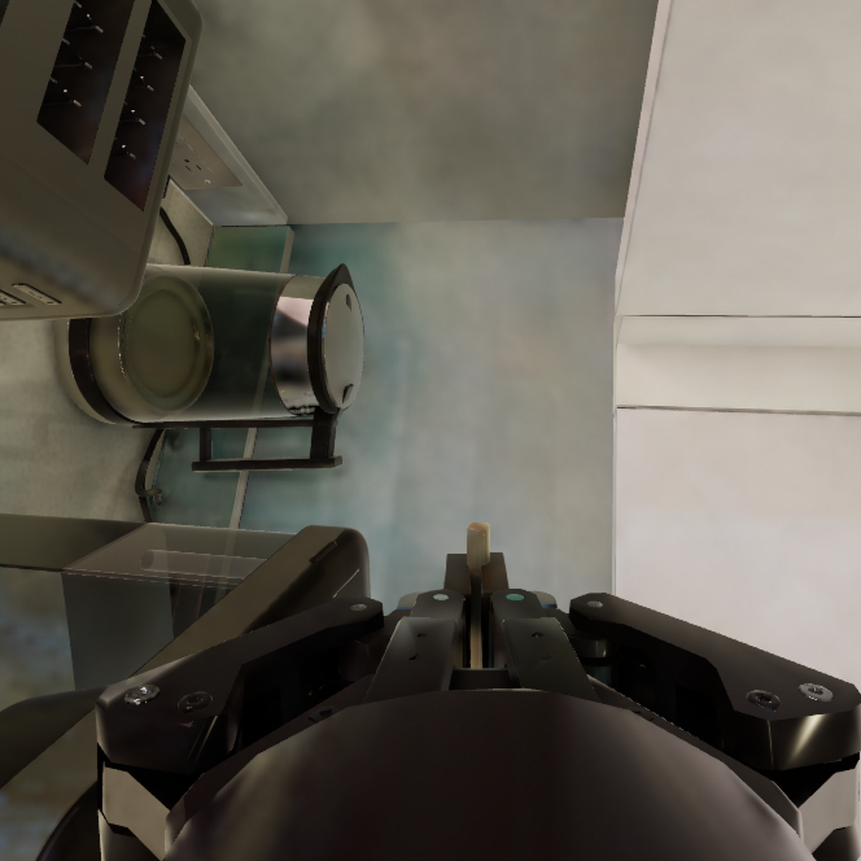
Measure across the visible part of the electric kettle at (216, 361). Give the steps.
True span: about 20.4 cm
Endpoints: (216, 268), (216, 471)
Span in pixels = 471 - 268 = 203 px
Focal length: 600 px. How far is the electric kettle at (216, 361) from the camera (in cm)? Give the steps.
Distance = focal length * true span / span in pixels = 600 * 20.4 / 203 = 60.3 cm
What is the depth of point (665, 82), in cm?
14.0
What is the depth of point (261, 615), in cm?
28.5
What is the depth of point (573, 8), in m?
0.476
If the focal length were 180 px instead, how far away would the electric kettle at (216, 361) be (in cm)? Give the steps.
Distance = focal length * true span / span in pixels = 180 * 20.4 / 203 = 18.1 cm
